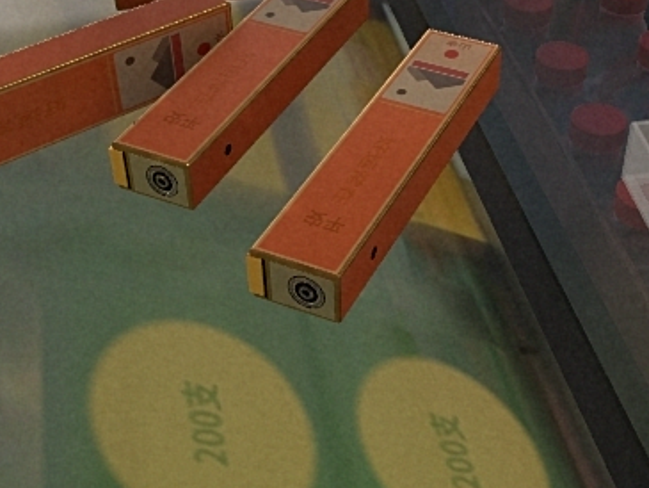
- width of the orange rectangular box at (384, 195): 2.0 centimeters
